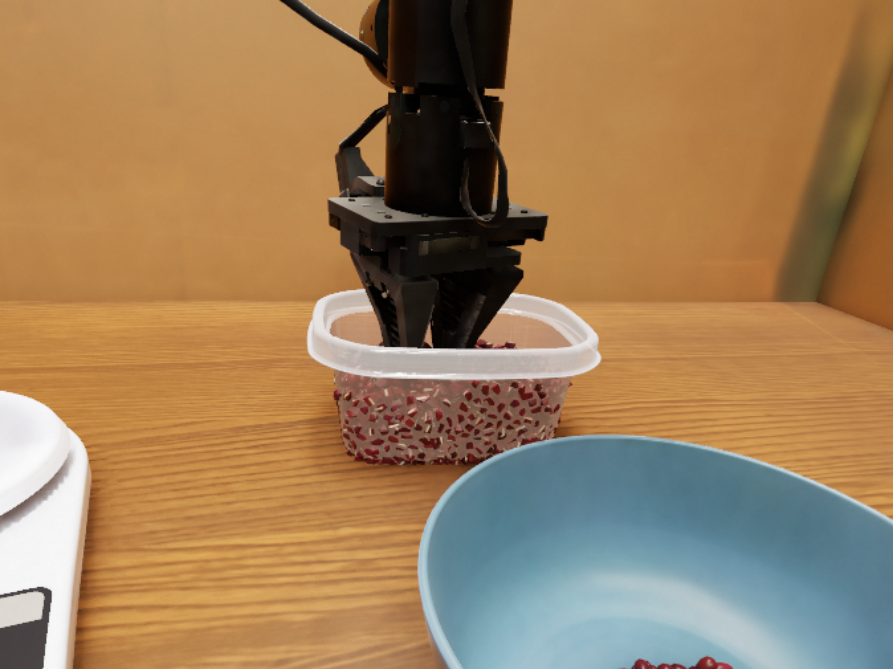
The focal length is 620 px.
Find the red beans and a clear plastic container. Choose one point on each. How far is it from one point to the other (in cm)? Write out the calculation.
Red beans: pixel (441, 460), depth ≈ 35.2 cm
Clear plastic container: pixel (346, 314), depth ≈ 38.9 cm
Gap in the image plane ≈ 10.5 cm
Depth gap = 38.9 − 35.2 = 3.7 cm
Distance = √(gap in the image plane² + depth gap²) = √(10.5² + 3.7²) = 11.1 cm
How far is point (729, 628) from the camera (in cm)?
24.5
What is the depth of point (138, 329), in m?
0.517
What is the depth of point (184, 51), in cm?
51.9
